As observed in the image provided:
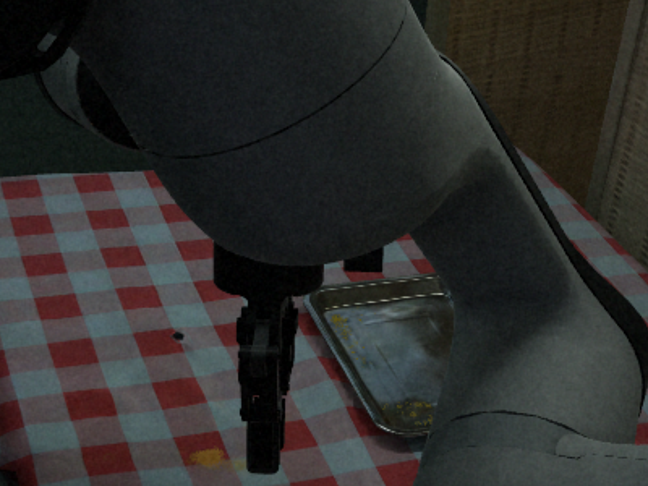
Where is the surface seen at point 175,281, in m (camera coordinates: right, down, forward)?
(-0.151, 0.039, 1.448)

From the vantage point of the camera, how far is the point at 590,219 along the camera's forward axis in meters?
1.630

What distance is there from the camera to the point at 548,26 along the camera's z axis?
2.010 metres

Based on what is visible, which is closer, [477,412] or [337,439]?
[477,412]

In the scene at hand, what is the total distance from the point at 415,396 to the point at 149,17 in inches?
35.86

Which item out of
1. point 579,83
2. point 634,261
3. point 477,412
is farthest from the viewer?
point 579,83

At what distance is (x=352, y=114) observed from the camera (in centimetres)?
46.4

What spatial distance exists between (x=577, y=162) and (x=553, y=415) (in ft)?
5.298

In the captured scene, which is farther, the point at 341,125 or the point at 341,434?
the point at 341,434

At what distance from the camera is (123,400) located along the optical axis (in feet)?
4.172

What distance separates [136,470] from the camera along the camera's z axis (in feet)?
3.911

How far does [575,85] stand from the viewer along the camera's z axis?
82.95 inches

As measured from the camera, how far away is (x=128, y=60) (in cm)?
45.0

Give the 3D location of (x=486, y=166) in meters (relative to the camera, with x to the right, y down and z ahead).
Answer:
(0.068, -0.032, 0.586)

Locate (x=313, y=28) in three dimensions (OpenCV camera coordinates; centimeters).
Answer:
(-0.3, -6.8, 44.6)

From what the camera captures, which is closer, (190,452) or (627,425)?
(627,425)

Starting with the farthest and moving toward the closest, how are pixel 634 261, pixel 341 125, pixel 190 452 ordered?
pixel 634 261
pixel 190 452
pixel 341 125

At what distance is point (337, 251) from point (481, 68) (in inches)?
59.33

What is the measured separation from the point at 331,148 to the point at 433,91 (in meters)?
0.053

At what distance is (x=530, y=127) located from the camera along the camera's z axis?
82.30 inches

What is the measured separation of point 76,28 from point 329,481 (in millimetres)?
839

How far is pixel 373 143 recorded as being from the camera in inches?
18.58

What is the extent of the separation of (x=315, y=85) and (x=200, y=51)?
3.9 cm
